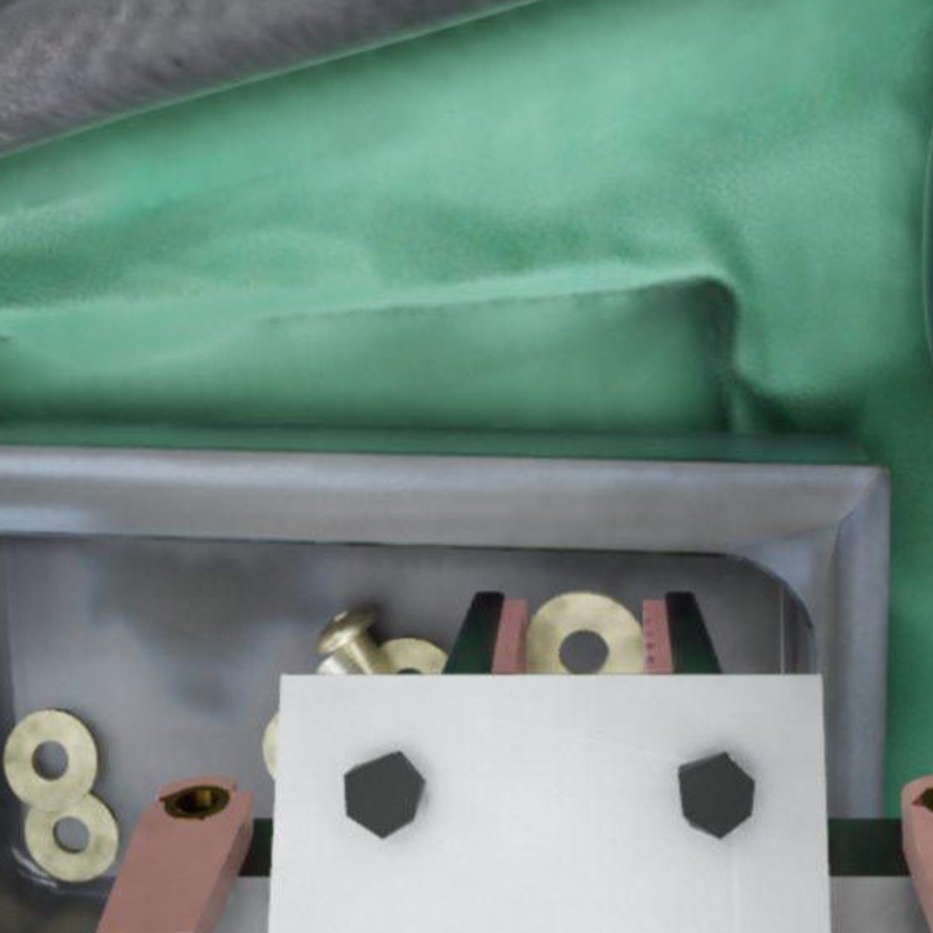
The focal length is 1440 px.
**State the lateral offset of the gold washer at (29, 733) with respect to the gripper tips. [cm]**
left: 9.8 centimetres

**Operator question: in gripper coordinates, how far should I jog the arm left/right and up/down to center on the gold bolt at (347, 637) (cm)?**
left: 3.9 centimetres, down: 1.0 centimetres

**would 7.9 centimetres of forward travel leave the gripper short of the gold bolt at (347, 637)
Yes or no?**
no

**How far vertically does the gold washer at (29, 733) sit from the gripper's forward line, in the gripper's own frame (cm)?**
down: 3.4 centimetres

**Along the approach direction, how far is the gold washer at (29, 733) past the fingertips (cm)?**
4.8 centimetres

